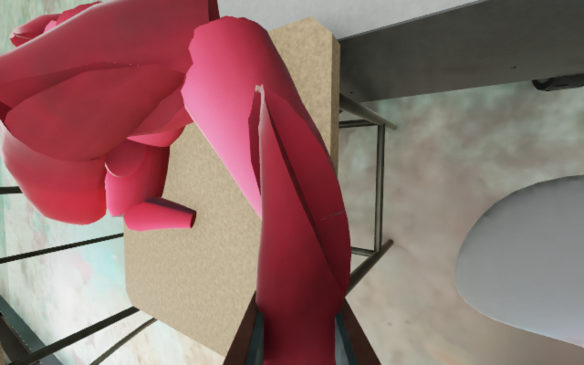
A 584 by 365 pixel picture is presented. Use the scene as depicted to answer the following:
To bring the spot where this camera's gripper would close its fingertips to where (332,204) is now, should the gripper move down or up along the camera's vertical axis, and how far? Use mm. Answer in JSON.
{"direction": "up", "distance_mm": 57}

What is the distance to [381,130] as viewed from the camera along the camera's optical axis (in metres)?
0.431

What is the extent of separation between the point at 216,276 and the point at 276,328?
14.4 centimetres

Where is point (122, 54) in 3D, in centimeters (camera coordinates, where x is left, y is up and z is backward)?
(8.8, 6.7, -12.1)

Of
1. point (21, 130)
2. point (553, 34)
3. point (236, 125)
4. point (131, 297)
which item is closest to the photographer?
point (236, 125)

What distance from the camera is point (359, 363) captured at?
7.9 centimetres

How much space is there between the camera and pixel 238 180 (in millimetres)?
121

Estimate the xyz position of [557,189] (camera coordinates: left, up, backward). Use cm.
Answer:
(-39.4, -1.0, -34.6)

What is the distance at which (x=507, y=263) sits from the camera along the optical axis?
36.5 cm

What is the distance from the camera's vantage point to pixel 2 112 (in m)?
0.146

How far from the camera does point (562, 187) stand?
1.127 feet

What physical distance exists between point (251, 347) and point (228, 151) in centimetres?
8.7

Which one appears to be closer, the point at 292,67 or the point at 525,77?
the point at 292,67

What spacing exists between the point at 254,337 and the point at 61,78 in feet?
0.541

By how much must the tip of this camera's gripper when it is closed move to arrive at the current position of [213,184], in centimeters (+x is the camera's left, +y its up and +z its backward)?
(7.8, 6.6, -9.8)

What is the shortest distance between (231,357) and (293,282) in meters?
0.034

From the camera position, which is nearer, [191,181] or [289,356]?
[289,356]

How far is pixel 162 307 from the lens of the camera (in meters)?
0.274

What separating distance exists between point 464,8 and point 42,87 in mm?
264

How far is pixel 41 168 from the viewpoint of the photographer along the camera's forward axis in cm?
17.1

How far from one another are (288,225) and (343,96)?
0.663ft

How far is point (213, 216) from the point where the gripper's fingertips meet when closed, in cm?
13.2

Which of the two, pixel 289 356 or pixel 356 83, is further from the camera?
pixel 356 83

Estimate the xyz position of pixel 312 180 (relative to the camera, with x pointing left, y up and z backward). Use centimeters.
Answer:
(-1.1, 0.1, -12.0)

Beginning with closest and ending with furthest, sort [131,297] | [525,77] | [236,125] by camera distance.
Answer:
[236,125] < [525,77] < [131,297]

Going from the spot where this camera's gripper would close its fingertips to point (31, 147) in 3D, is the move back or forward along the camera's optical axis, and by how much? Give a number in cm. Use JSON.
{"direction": "forward", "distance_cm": 2.7}

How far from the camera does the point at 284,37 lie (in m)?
0.176
